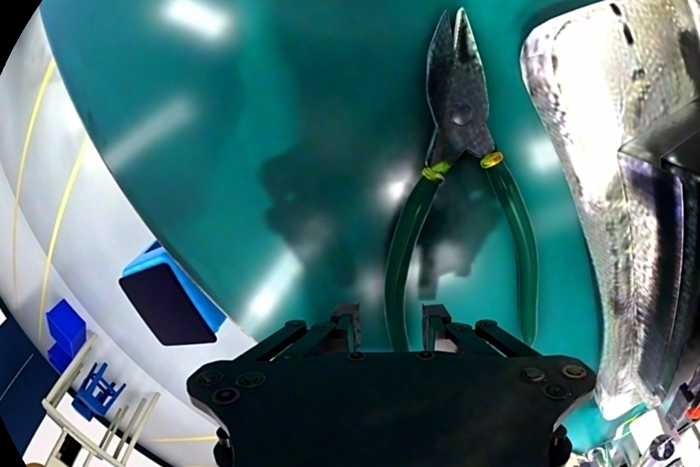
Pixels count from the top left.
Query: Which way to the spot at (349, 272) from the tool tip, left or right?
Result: My answer: left.
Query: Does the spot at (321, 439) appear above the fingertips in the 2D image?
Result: No.
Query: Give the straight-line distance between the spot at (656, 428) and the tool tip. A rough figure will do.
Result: Close to 39 centimeters.
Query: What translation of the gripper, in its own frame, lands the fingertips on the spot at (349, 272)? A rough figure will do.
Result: It's 2 centimeters to the left, 2 centimeters up and 1 centimeter forward in the gripper's frame.
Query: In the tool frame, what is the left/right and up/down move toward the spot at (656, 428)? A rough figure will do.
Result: To line the gripper up with the spot at (656, 428) in its own frame, it should move 33 centimeters to the right and 20 centimeters down.
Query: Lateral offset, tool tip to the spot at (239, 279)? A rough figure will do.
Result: Estimate: 8 centimeters to the left.
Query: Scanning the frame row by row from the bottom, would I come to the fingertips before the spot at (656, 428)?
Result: No.
